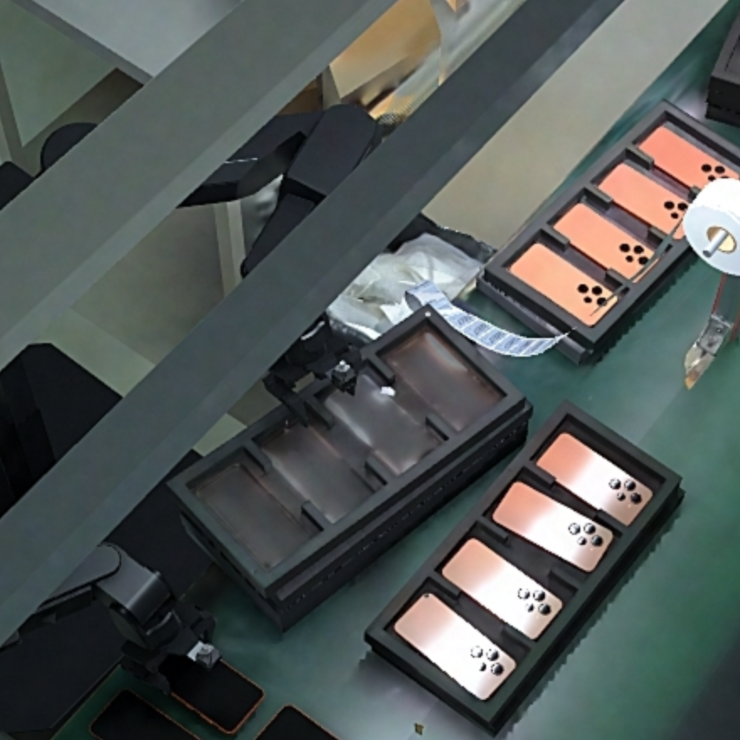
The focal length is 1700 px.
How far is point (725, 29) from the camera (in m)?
3.09
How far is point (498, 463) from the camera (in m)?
2.60
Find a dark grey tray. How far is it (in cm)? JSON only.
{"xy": [261, 517], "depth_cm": 238.0}
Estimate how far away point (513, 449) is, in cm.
260.4
